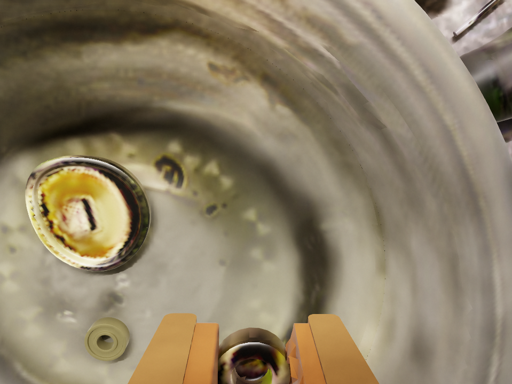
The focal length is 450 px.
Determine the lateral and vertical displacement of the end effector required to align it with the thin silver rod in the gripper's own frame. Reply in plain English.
48 millimetres right and 50 millimetres up to line up with the thin silver rod.
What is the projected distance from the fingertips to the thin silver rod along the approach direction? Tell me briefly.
50 millimetres forward.
